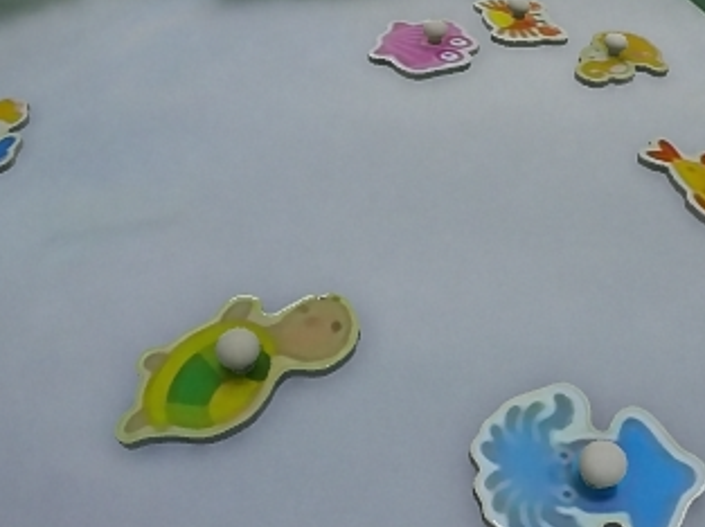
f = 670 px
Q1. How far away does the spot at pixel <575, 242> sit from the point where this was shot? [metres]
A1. Depth: 0.226 m.

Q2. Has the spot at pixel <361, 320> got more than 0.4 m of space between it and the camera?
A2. Nope.

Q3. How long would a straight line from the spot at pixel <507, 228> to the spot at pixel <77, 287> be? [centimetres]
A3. Around 15.4 cm.

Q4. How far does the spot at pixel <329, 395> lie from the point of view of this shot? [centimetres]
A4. Estimated at 18.7 cm.

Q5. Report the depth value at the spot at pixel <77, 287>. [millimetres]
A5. About 221 mm.

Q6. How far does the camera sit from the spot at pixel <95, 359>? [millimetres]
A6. 199 mm from the camera.

